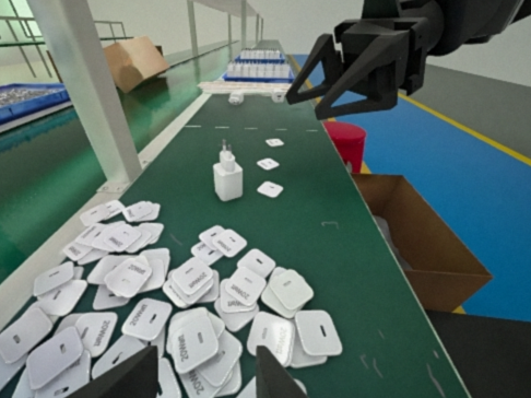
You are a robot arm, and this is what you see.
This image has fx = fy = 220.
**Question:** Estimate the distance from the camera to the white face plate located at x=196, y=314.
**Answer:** About 17.8 centimetres

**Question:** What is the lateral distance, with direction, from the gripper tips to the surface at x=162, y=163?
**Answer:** Left: 12.9 centimetres

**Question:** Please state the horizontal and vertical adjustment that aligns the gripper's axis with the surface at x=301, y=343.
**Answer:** Right: 5.6 centimetres and down: 6.7 centimetres

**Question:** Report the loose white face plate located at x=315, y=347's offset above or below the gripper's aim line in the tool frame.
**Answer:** Down: 6.9 centimetres

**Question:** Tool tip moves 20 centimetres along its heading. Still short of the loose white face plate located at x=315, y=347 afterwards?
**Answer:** No

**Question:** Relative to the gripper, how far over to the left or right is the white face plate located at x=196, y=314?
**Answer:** Left: 2.5 centimetres

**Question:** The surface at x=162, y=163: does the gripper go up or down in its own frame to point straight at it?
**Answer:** Up

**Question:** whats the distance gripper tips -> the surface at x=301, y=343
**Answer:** About 13.1 centimetres

